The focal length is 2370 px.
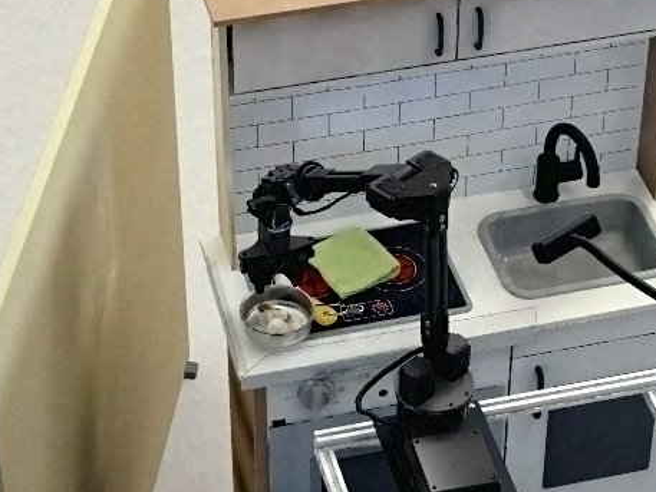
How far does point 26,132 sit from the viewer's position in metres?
4.544

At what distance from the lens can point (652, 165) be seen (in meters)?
3.296

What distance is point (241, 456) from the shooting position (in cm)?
343.3

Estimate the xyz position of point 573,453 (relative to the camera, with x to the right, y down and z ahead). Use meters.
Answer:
(0.344, 0.292, 3.312)

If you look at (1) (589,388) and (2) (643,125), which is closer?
(1) (589,388)

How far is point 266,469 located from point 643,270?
0.595 metres

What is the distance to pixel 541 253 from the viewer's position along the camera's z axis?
2.754 m

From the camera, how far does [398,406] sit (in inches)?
114.52

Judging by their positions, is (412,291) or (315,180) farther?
(412,291)

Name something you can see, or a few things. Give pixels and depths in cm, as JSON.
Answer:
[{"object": "green folded cloth", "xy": [356, 270], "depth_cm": 318.5}, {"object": "silver pan", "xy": [274, 294], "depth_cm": 313.5}]

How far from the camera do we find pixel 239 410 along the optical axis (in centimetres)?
338.3

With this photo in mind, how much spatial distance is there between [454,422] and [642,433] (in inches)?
20.22

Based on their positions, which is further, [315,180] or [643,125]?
[643,125]

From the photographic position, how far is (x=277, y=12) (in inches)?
114.72

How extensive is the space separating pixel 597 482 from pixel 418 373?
0.619m

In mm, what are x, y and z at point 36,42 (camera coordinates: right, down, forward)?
(-586, -410, 4769)

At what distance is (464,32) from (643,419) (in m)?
0.637

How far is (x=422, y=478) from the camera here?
9.292 feet
